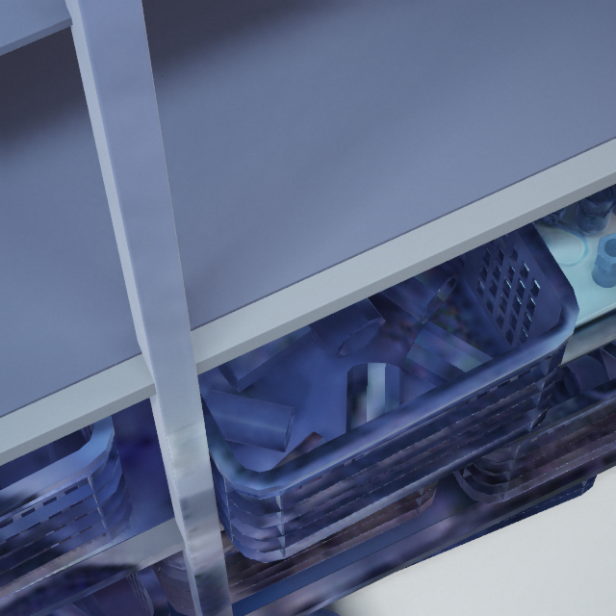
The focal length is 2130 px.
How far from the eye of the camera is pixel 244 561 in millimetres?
2120

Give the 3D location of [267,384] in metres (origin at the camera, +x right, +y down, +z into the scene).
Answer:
(-0.036, 0.068, 1.892)

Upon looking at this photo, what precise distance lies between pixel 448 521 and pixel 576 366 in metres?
0.247

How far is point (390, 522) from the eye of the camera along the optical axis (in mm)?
2242

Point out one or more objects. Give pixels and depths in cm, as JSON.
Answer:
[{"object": "metal shelf rack", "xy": [180, 413], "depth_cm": 151.5}, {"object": "pipe fitting", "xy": [254, 427], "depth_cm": 183.6}]

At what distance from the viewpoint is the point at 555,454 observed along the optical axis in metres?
2.199

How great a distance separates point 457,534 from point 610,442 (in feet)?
0.617

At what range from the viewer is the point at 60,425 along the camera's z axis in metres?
1.441

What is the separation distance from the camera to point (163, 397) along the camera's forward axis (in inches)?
57.95

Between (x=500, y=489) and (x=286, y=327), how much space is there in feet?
2.612

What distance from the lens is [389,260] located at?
1.485 meters

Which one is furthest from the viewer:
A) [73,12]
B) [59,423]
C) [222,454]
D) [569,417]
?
[569,417]

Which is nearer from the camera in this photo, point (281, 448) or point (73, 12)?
point (73, 12)

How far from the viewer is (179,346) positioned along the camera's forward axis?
4.597ft

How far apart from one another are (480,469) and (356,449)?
53.3cm

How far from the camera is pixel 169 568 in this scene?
2.081 meters

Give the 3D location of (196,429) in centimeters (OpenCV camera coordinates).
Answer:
(-8.1, 8.9, 155.9)

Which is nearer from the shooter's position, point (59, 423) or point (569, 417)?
point (59, 423)
